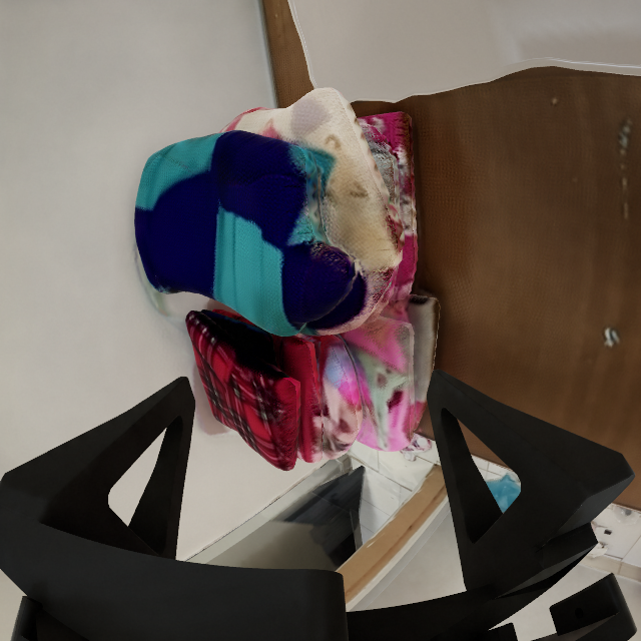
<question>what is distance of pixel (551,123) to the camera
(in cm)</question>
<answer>16.8 cm</answer>
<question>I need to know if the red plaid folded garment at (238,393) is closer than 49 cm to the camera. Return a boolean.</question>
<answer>true</answer>
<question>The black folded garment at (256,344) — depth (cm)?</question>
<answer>25.3 cm</answer>
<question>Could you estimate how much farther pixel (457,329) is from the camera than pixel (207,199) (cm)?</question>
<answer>8.9 cm</answer>
